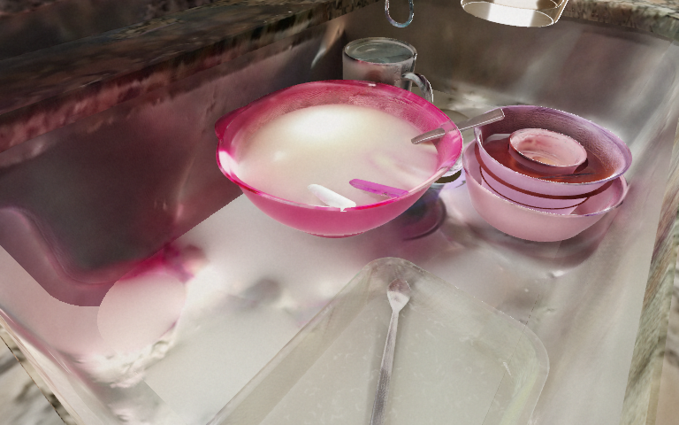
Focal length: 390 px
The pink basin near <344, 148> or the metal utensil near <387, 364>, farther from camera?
the pink basin
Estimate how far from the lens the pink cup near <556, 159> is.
360 millimeters
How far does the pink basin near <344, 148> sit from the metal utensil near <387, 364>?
177 millimeters
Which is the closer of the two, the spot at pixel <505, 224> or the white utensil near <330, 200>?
the white utensil near <330, 200>
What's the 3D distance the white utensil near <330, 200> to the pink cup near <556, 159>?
231 millimeters
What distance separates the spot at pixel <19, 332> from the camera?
182 millimeters
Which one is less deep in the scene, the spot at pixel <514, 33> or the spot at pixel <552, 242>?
the spot at pixel <552, 242>
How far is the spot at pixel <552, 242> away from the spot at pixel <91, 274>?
368 millimeters
